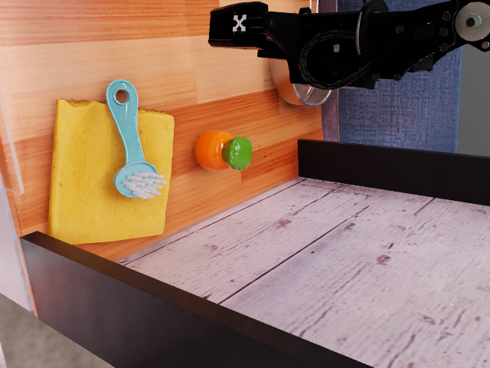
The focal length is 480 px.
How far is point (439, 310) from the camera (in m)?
0.308
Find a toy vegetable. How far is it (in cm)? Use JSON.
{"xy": [220, 154], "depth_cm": 45.2}
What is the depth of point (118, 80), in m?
0.381
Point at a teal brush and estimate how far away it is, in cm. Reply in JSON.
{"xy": [124, 116], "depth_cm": 39.0}
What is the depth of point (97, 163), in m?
0.378
